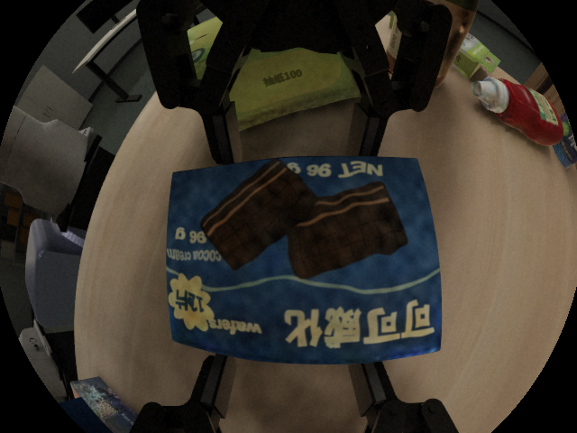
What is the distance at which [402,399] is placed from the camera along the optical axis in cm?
9.4

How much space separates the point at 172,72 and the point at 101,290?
0.781 feet

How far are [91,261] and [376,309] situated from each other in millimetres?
294

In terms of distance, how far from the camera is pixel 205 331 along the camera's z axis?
0.243 feet

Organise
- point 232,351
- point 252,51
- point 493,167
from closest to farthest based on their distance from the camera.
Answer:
1. point 232,351
2. point 252,51
3. point 493,167

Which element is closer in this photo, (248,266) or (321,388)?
(248,266)

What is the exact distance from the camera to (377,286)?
2.68 inches

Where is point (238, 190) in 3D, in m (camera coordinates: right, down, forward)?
(-0.021, -0.011, 0.085)

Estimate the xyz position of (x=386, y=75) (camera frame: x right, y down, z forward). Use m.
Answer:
(0.043, -0.062, 0.067)

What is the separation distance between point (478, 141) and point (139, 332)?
1.222ft

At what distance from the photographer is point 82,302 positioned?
0.156m

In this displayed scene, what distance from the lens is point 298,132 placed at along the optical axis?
0.152m

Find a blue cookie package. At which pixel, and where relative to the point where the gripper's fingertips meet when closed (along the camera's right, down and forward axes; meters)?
(271, 278), offset (-0.009, -0.057, -0.020)

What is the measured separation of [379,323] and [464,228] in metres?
0.116

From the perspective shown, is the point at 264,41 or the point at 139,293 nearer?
the point at 264,41

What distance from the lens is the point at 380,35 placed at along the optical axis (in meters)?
0.172

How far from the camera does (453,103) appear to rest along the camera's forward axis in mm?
138

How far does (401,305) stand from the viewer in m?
0.065
